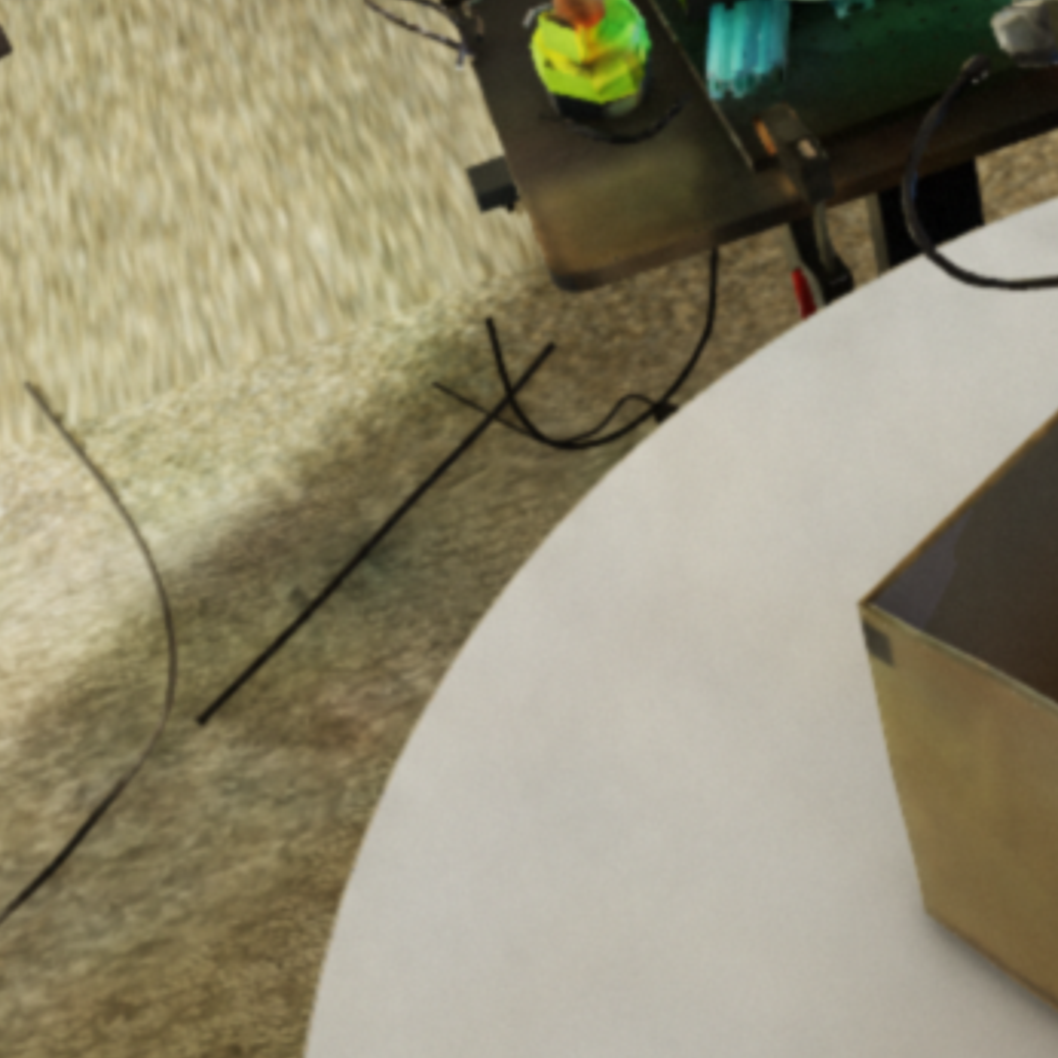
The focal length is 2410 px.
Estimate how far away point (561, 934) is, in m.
1.356
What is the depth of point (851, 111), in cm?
175.5
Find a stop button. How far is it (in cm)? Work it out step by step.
Position in the image: (616, 62)
Edges: (532, 51), (651, 51)
Span in the image = 651 - 532 = 119 px
True span ~ 9.0 cm
Distance = focal length * true span / span in the image = 2410 * 9.0 / 119 = 182.3 cm
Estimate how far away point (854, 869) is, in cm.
133.9
